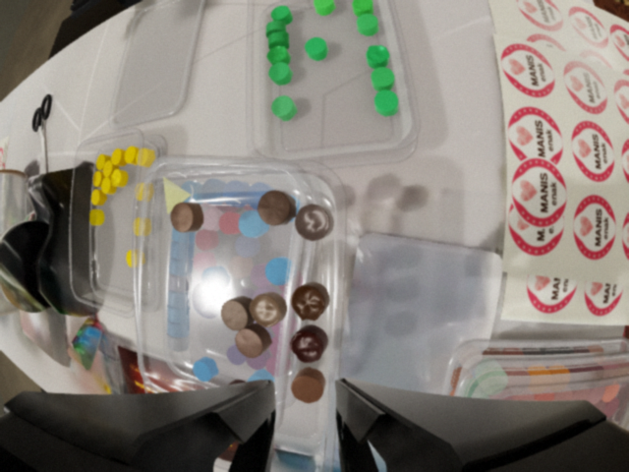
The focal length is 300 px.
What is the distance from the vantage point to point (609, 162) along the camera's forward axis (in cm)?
16.1

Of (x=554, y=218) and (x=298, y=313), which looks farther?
(x=554, y=218)

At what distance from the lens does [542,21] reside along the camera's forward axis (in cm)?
17.1

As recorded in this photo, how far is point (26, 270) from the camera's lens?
0.21 metres

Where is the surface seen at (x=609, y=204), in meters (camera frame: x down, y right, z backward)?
(-0.026, 0.245, -0.163)

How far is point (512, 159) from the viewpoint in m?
0.18

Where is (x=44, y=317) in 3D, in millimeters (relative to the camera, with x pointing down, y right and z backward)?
(111, -370, -285)

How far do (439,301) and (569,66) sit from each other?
0.24 m

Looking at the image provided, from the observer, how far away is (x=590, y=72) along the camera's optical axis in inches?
6.28

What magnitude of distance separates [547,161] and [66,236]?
0.46m

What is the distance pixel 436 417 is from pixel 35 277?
0.37 meters

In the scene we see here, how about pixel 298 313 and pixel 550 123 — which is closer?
pixel 298 313

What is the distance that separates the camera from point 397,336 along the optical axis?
0.681 feet

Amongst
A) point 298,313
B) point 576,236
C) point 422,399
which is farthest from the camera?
point 576,236

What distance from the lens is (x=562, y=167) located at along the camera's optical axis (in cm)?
17.4

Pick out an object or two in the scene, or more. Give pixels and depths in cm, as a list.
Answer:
- brown sweet (314,340): 14.3 cm
- green sweet (319,53): 20.6 cm
- brown cylinder (191,217): 15.9 cm

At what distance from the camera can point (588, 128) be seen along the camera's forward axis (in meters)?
0.17

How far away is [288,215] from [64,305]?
0.30 m
